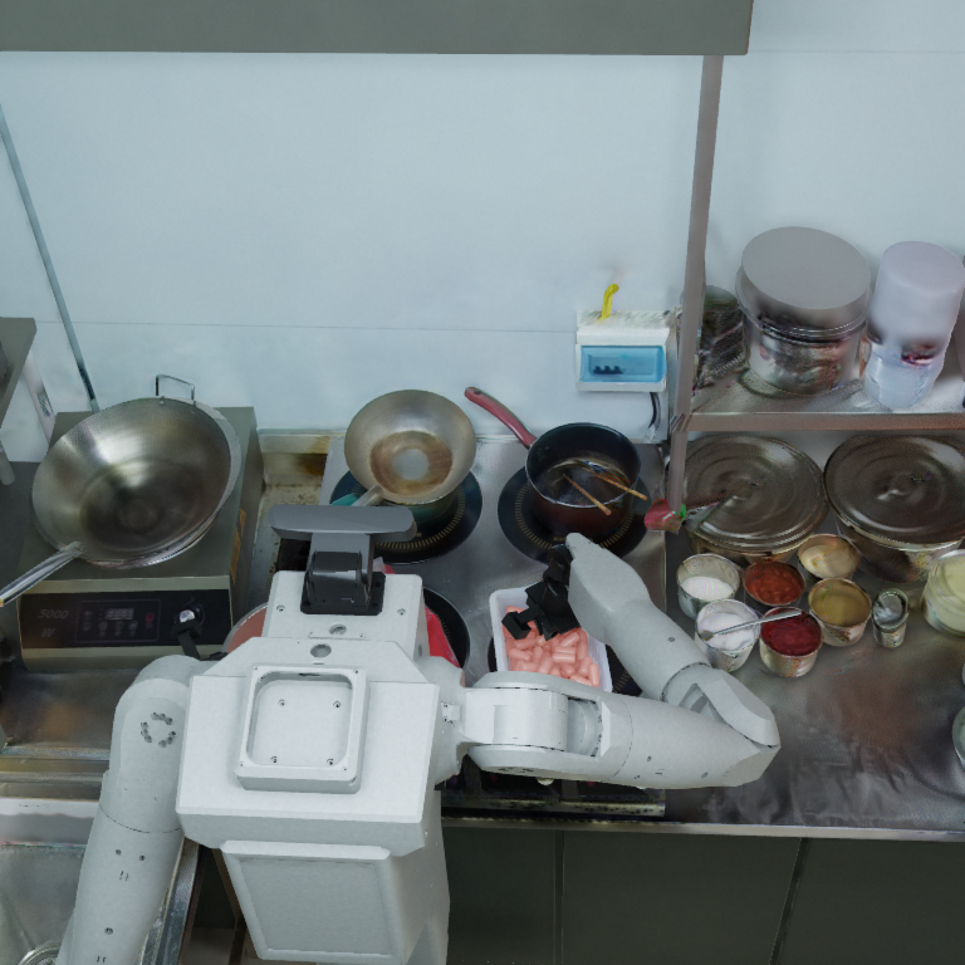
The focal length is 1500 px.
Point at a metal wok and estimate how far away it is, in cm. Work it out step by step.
Pixel: (439, 449)
Opposite edges: (344, 450), (475, 442)
Size in the image = √((475 - 344)² + (450 - 442)²) = 131 px
Real size ≈ 24.4 cm
Distance = focal length · real size / size in the image = 1500 · 24.4 / 131 = 279.4 cm
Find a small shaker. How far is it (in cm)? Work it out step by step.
Pixel: (886, 613)
Opposite edges: (890, 588), (890, 647)
Size in the image = 647 - 588 = 59 px
Real size ≈ 11.3 cm
Distance = focal length · real size / size in the image = 1500 · 11.3 / 59 = 287.3 cm
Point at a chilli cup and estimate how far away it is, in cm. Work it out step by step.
Pixel: (772, 593)
Opposite edges: (743, 592), (805, 582)
Size in the image = √((805 - 743)² + (592 - 582)²) = 63 px
Real size ≈ 11.7 cm
Distance = focal length · real size / size in the image = 1500 · 11.7 / 63 = 278.6 cm
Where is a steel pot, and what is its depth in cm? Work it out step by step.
Pixel: (788, 290)
Opposite edges: (778, 389), (818, 230)
Size in the image = √((818 - 778)² + (389 - 230)²) = 164 px
Real size ≈ 27.5 cm
Distance = focal length · real size / size in the image = 1500 · 27.5 / 164 = 251.5 cm
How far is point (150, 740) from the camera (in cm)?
182.1
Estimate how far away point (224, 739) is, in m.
1.607
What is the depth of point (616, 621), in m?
2.259
